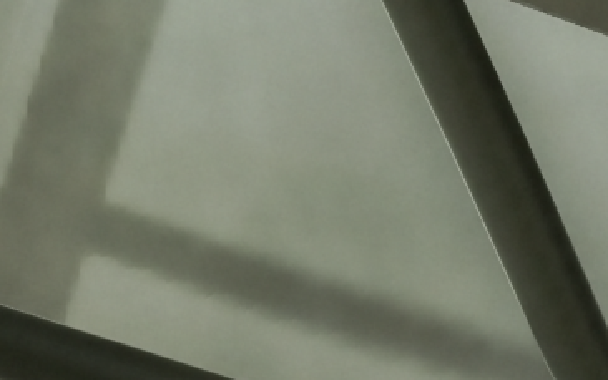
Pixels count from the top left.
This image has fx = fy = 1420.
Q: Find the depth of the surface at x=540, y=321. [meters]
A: Its depth is about 0.136 meters.
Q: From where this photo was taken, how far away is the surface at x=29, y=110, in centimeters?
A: It's about 18.3 centimeters away.
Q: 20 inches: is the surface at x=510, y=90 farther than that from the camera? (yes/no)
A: no
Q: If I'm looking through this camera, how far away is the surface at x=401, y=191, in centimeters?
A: Roughly 18.3 centimeters from the viewpoint.
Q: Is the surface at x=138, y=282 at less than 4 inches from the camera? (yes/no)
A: no
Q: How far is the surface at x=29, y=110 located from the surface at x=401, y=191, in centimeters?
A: Somewhere around 4.9 centimeters.
